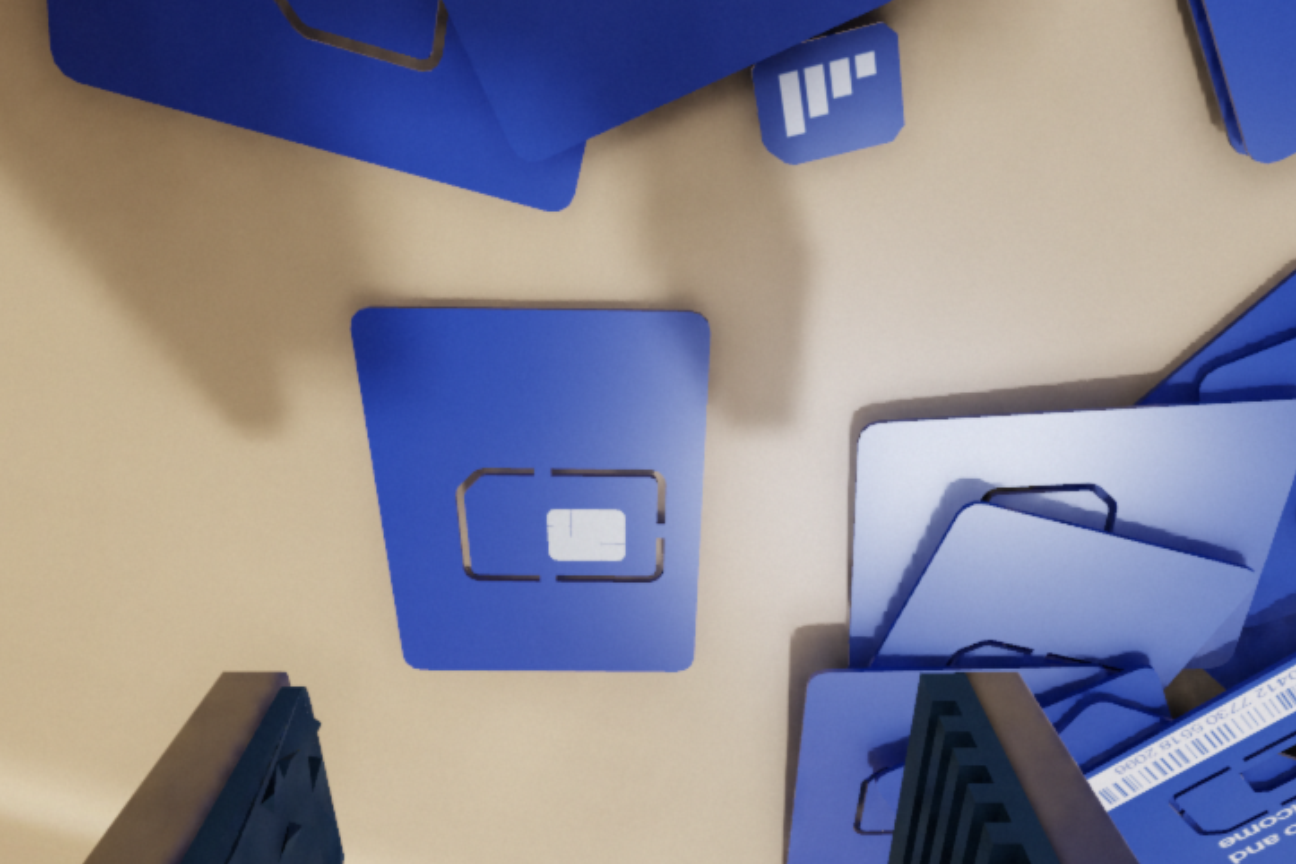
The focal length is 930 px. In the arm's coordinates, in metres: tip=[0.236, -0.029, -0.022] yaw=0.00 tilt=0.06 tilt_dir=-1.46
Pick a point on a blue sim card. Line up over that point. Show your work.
Blue sim card: pixel (135, 49)
Where the gripper would land: (628, 528)
Offset right in the image ≈ -0.050 m
Offset up in the image ≈ 0.057 m
Image right, in the arm's axes = (cos(yaw), sin(yaw)) = (cos(0.00), sin(0.00)) = (1.000, 0.000)
Image up, in the arm's axes = (-sin(yaw), cos(yaw)) = (0.000, 1.000)
Move = offset right × image right + offset up × image up = -0.050 × (1.000, 0.000) + 0.057 × (0.000, 1.000) = (-0.050, 0.057) m
Goal = tip + move = (0.236, -0.029) + (-0.050, 0.057) = (0.186, 0.028) m
Length of the move = √((-0.050)² + 0.057²) = 0.076 m
Lined up before the move (within 0.02 m)? 0.076 ≥ 0.02, so no
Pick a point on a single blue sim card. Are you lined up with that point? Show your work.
Single blue sim card: pixel (479, 398)
Where the gripper would land: (628, 528)
Offset right in the image ≈ -0.018 m
Offset up in the image ≈ 0.019 m
Image right, in the arm's axes = (cos(yaw), sin(yaw)) = (cos(0.00), sin(0.00)) = (1.000, 0.000)
Image up, in the arm's axes = (-sin(yaw), cos(yaw)) = (0.000, 1.000)
Move = offset right × image right + offset up × image up = -0.018 × (1.000, 0.000) + 0.019 × (0.000, 1.000) = (-0.018, 0.019) m
Goal = tip + move = (0.236, -0.029) + (-0.018, 0.019) = (0.218, -0.010) m
Length of the move = √((-0.018)² + 0.019²) = 0.026 m
Lined up (within 0.02 m)? 0.026 ≥ 0.02, so no
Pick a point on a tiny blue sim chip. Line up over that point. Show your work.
Tiny blue sim chip: pixel (838, 72)
Where the gripper would land: (628, 528)
Offset right in the image ≈ 0.023 m
Offset up in the image ≈ 0.055 m
Image right, in the arm's axes = (cos(yaw), sin(yaw)) = (cos(0.00), sin(0.00)) = (1.000, 0.000)
Image up, in the arm's axes = (-sin(yaw), cos(yaw)) = (0.000, 1.000)
Move = offset right × image right + offset up × image up = 0.023 × (1.000, 0.000) + 0.055 × (0.000, 1.000) = (0.023, 0.055) m
Goal = tip + move = (0.236, -0.029) + (0.023, 0.055) = (0.259, 0.026) m
Length of the move = √(0.023² + 0.055²) = 0.060 m
Lined up before the move (within 0.02 m)? 0.060 ≥ 0.02, so no
